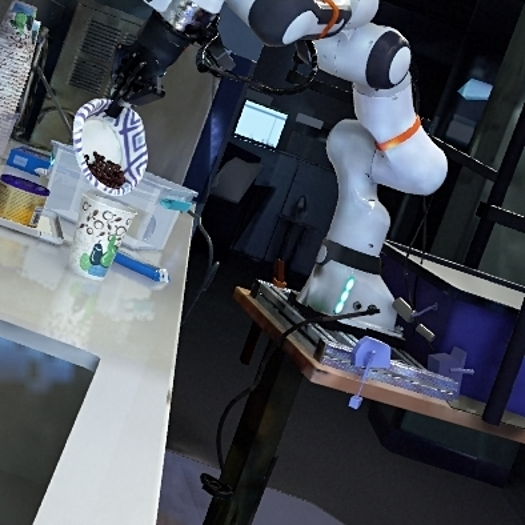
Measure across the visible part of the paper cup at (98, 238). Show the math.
Real size: about 7.1 cm
Edge pixels: (74, 230), (119, 245)
Apparent size = sqrt((119 - 74)^2 + (245 - 230)^2) = 47 px
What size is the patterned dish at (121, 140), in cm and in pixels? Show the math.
Real size: about 14.7 cm
Edge pixels: (110, 100), (110, 194)
Apparent size = 194 - 100 = 94 px
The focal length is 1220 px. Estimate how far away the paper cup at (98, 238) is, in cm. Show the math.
Depth = focal length * real size / apparent size = 1220 * 7.1 / 47 = 184.3 cm
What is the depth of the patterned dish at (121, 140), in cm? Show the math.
Depth = focal length * real size / apparent size = 1220 * 14.7 / 94 = 190.8 cm
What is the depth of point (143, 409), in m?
1.229
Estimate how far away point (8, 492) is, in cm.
134.2
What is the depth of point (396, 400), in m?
2.194
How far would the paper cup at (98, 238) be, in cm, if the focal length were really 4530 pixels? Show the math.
Depth = focal length * real size / apparent size = 4530 * 7.1 / 47 = 684.3 cm
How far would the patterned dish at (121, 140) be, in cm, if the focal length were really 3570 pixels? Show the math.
Depth = focal length * real size / apparent size = 3570 * 14.7 / 94 = 558.3 cm
